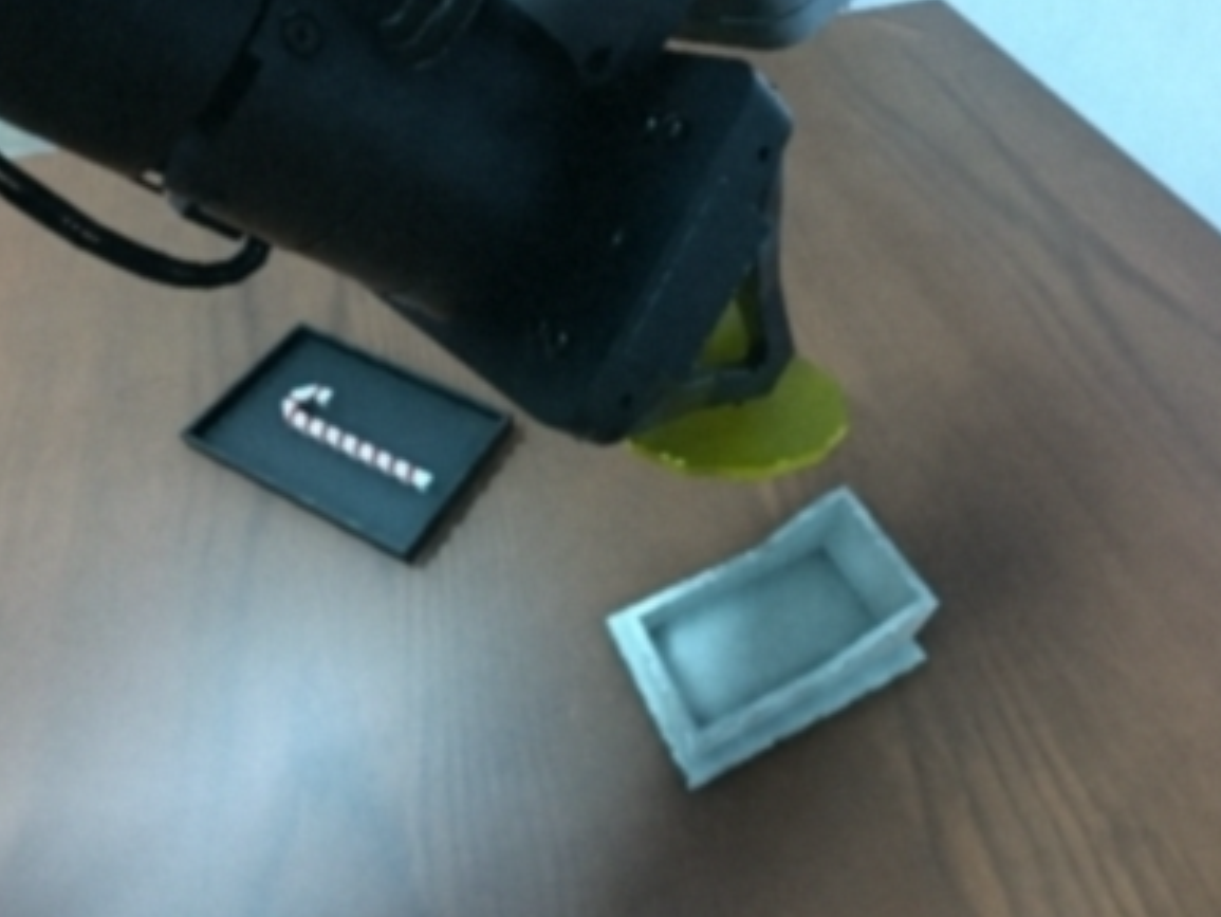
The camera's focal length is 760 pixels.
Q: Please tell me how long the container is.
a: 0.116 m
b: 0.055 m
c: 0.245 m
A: a
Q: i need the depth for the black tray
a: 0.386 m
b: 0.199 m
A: a
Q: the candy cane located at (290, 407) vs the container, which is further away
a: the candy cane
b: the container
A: a
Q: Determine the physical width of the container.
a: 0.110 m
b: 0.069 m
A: b
